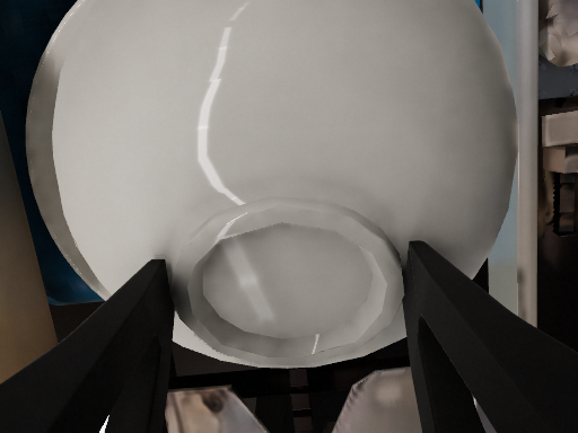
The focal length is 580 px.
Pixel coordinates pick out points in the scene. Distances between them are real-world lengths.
[INFO] line length the point at (298,104) to the point at (174,333): 0.06 m.
[INFO] the point at (174,333) observed depth: 0.13 m.
[INFO] more remote of the point at (298,104) and the point at (352,368): The point at (352,368).
[INFO] the point at (80,177) camera depth: 0.11 m.
[INFO] the point at (35,86) compared to the point at (215,164), nearer: The point at (215,164).
